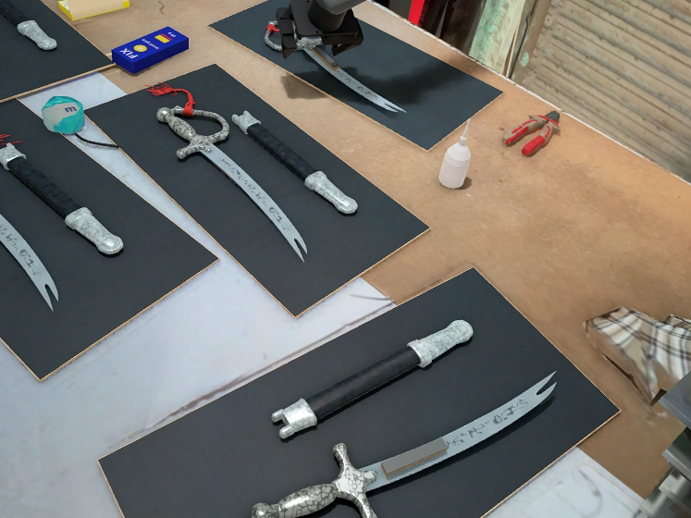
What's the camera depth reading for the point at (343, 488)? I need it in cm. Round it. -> 63 centimeters
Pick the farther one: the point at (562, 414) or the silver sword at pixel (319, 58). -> the silver sword at pixel (319, 58)
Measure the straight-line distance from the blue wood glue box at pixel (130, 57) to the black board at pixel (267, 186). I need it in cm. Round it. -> 37 centimeters
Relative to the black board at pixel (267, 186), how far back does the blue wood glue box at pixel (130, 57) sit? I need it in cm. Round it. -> 14 centimeters
